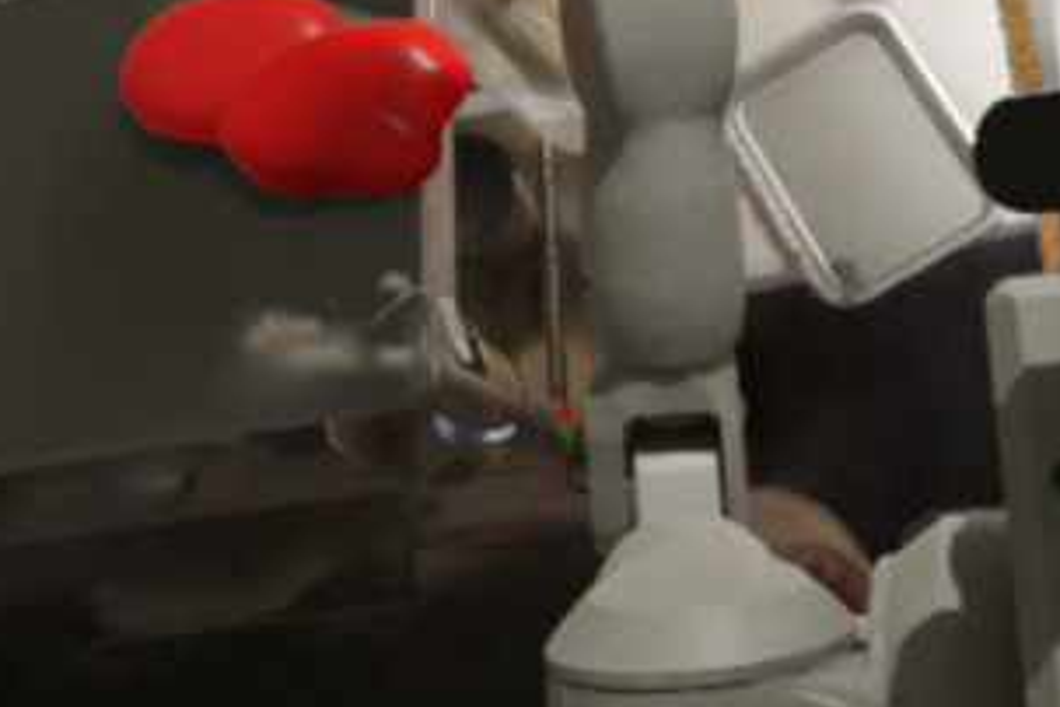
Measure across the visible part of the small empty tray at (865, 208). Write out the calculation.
Physical span ≈ 18.4 cm
Opposite edges: (766, 206), (951, 98)
Span in the image = √((951 − 766)² + (206 − 98)²) = 214 px
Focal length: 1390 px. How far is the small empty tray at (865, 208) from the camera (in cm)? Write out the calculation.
Depth = focal length × physical span / span in the image = 1390 × 18.4 / 214 = 119.5 cm
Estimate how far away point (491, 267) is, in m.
1.34
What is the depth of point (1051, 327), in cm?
42.9
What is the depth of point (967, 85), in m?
1.22
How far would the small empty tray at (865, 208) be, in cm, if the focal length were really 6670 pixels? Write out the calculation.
Depth = focal length × physical span / span in the image = 6670 × 18.4 / 214 = 573.5 cm
